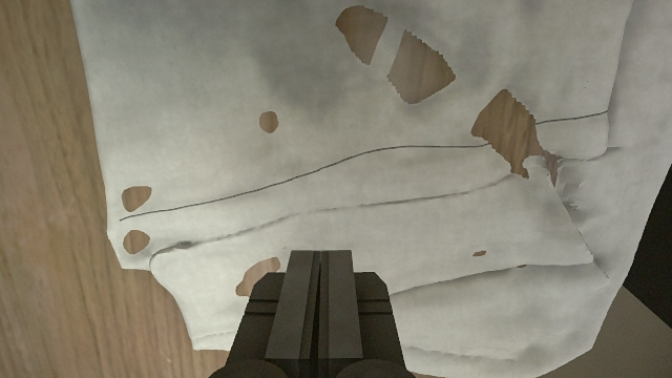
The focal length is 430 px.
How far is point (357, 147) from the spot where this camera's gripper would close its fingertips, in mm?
69

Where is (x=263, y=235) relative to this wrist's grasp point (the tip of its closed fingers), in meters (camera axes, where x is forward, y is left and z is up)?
(0.070, 0.025, 0.007)

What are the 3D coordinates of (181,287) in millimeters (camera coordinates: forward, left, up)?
(170, 61, -39)

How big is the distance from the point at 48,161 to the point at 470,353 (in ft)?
0.602

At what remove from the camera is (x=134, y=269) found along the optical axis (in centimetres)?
17.5

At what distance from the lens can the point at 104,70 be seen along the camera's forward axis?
14.4cm

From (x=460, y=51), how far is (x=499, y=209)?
58mm

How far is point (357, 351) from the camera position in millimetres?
64

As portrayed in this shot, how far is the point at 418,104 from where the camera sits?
15.1 centimetres

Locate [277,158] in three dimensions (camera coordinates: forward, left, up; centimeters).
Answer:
(15.6, 2.1, 1.1)

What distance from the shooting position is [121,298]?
17.9 cm

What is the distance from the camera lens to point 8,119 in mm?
154

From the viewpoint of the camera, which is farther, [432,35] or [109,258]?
[109,258]

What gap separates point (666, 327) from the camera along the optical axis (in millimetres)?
1217

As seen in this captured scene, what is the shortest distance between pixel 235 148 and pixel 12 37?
83mm

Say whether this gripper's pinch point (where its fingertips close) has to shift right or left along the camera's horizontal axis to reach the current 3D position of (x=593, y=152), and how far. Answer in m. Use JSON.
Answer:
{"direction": "right", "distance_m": 0.091}

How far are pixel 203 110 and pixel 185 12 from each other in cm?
3.1

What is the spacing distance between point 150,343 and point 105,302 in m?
0.026

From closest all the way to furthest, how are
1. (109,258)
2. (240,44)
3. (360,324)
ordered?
(360,324) → (240,44) → (109,258)

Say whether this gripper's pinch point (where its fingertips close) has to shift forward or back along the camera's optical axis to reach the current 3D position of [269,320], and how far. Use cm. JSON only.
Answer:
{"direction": "back", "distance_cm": 1.7}

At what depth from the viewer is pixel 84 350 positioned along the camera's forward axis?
18.9 cm

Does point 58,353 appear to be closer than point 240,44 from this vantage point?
No

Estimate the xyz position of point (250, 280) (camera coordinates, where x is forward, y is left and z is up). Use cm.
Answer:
(17.6, 3.5, -3.8)

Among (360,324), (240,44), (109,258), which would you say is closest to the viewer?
(360,324)

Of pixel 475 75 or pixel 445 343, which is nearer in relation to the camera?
pixel 475 75

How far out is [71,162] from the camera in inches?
6.27
